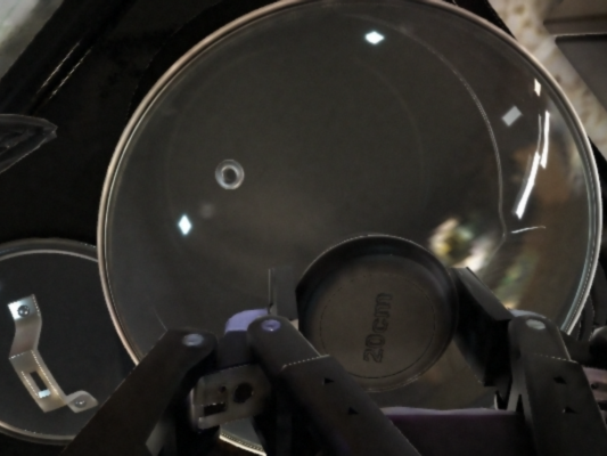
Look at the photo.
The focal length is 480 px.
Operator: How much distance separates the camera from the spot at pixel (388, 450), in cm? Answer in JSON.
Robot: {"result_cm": 7.4}
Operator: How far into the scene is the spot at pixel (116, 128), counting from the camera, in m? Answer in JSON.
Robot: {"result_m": 0.318}
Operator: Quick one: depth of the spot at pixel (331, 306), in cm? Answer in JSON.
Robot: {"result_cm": 14.5}
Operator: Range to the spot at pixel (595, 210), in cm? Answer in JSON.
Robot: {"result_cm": 19.4}
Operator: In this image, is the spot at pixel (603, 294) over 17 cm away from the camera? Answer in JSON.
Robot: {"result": true}
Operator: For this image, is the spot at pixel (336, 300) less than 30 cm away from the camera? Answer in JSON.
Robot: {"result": true}
